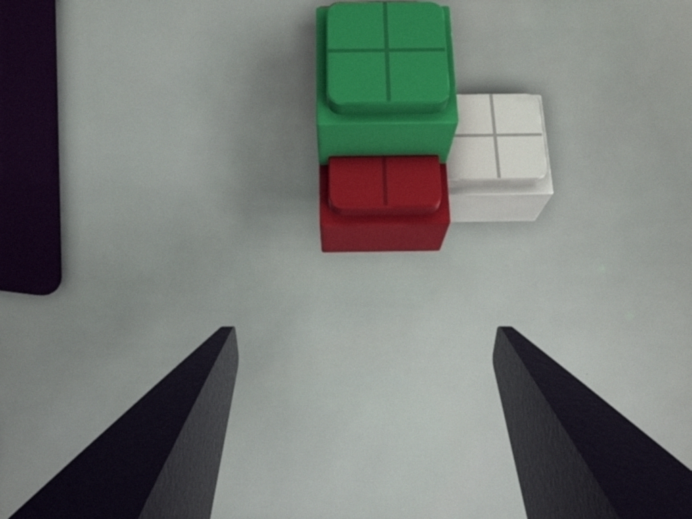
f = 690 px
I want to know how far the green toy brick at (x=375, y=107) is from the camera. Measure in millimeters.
Somewhere near 148mm.
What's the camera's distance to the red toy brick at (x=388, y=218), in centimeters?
16.4cm.
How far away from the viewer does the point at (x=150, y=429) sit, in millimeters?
Around 101mm.
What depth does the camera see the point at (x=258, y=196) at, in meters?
0.227m.
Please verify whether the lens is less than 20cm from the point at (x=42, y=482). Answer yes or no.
no
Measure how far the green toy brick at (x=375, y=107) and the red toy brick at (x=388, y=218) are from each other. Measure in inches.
That's roughly 1.1in.
